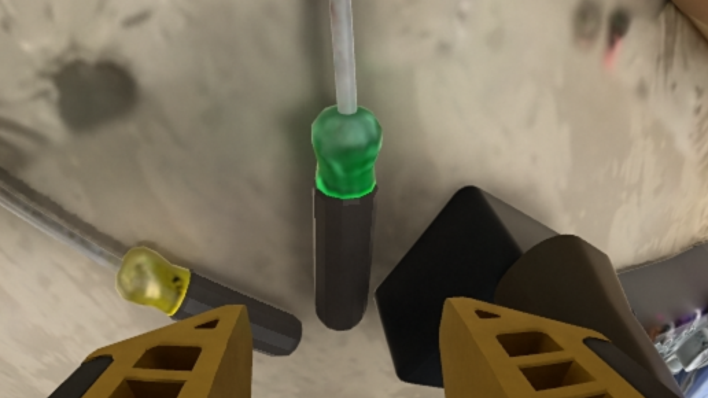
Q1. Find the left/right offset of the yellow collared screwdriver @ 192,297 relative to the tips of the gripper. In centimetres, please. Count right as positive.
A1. -5.8

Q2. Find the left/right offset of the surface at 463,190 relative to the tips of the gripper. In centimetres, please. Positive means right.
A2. 5.3

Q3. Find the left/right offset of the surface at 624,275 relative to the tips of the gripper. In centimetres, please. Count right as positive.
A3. 18.5

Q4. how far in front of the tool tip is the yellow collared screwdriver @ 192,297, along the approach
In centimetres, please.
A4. 5.7

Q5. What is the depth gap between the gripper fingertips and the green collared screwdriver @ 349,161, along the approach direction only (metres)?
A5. 0.057

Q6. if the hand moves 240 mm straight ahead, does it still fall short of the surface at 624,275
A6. nope

